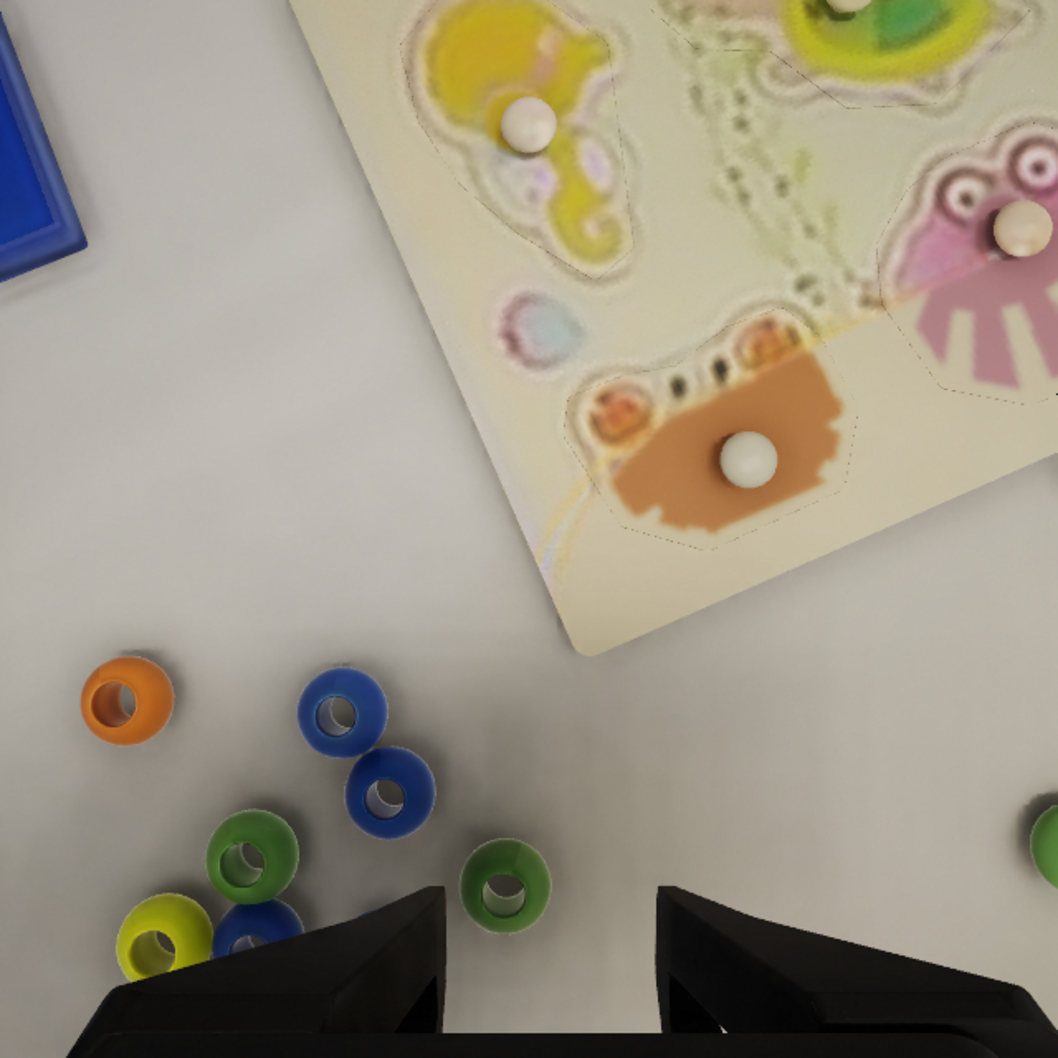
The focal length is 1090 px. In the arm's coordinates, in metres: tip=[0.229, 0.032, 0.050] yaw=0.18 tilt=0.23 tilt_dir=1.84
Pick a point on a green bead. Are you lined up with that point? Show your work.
Green bead: pixel (473, 872)
Going straight down, the gripper lands at: (551, 822)
Offset right in the picture ≈ -0.016 m
Offset up in the picture ≈ -0.007 m
Picture right, in the arm's axes = (cos(yaw), sin(yaw)) = (cos(0.18), sin(0.18)) = (0.984, 0.179)
Picture up, in the arm's axes = (-sin(yaw), cos(yaw)) = (-0.179, 0.984)
Move = offset right × picture right + offset up × picture up = -0.016 × (0.984, 0.179) + (-0.007) × (-0.179, 0.984) = (-0.014, -0.010) m
New position = tip + move = (0.229, 0.032) + (-0.014, -0.010) = (0.215, 0.022) m
Length of the move = √((-0.014)² + (-0.010)²) = 0.017 m
Lined up (within 0.02 m)? 0.017 < 0.02, so yes
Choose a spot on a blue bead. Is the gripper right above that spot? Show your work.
Blue bead: pixel (326, 744)
Going straight down, the gripper lands at: (551, 822)
Offset right in the picture ≈ -0.047 m
Offset up in the picture ≈ 0.018 m
Picture right, in the arm's axes = (cos(yaw), sin(yaw)) = (cos(0.18), sin(0.18)) = (0.984, 0.179)
Picture up, in the arm's axes = (-sin(yaw), cos(yaw)) = (-0.179, 0.984)
Move = offset right × picture right + offset up × picture up = -0.047 × (0.984, 0.179) + 0.018 × (-0.179, 0.984) = (-0.049, 0.009) m
New position = tip + move = (0.229, 0.032) + (-0.049, 0.009) = (0.180, 0.041) m
Length of the move = √((-0.049)² + 0.009²) = 0.050 m
Lined up (within 0.02 m)? 0.050 ≥ 0.02, so no
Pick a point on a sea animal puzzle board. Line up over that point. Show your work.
Sea animal puzzle board: pixel (716, 228)
Going straight down, the gripper lands at: (551, 822)
Offset right in the picture ≈ 0.036 m
Offset up in the picture ≈ 0.128 m
Picture right, in the arm's axes = (cos(yaw), sin(yaw)) = (cos(0.18), sin(0.18)) = (0.984, 0.179)
Picture up, in the arm's axes = (-sin(yaw), cos(yaw)) = (-0.179, 0.984)
Move = offset right × picture right + offset up × picture up = 0.036 × (0.984, 0.179) + 0.128 × (-0.179, 0.984) = (0.013, 0.132) m
New position = tip + move = (0.229, 0.032) + (0.013, 0.132) = (0.242, 0.164) m
Length of the move = √(0.013² + 0.132²) = 0.133 m
Already lined up (within 0.02 m)? 0.133 ≥ 0.02, so no
